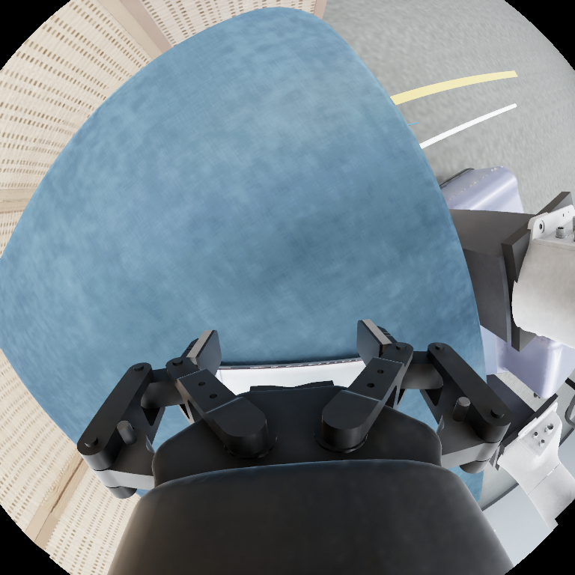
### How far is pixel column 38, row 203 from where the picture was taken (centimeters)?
about 17.9 centimeters

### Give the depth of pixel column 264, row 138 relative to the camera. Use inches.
about 7.2 inches

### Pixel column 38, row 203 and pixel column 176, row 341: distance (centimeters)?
about 25.1 centimeters

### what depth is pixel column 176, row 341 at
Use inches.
about 9.1 inches

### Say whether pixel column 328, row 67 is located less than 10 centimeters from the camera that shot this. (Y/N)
N

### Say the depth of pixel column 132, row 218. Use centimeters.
about 19.5 centimeters

